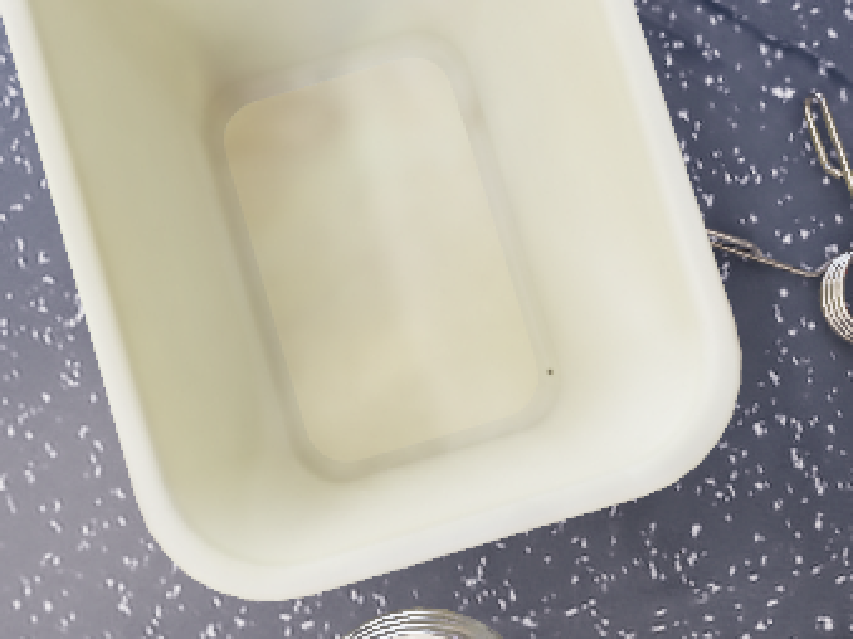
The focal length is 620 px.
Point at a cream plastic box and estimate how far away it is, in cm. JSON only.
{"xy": [484, 338], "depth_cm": 34.5}
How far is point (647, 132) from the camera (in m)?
0.20
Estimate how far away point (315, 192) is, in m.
0.35
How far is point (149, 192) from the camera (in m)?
0.25
